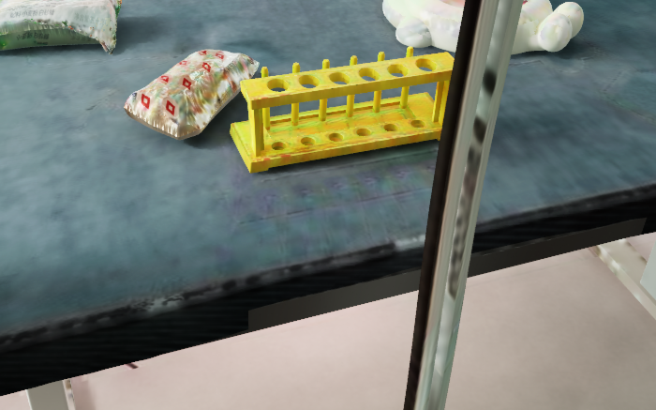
Camera distance of the point at <9, 366>? 70.5 centimetres.
Report the depth difference of the point at <294, 45> with respect to the diamond patterned snack bag at pixel <216, 81>. 15.1 centimetres.
What's the distance to the yellow test tube rack at pixel <308, 134> from the camera position? 92.6 centimetres.
what is distance of the point at <361, 236> to the camera 81.5 centimetres.
Does the point at <255, 200> fall at a range of less than 30 centimetres from the camera? Answer yes or no. No.
Along the viewing direction, how far away is the point at <484, 213>? 85.0 centimetres.
how far away is the point at <2, 11> from the camera in this shot 103.6 centimetres.
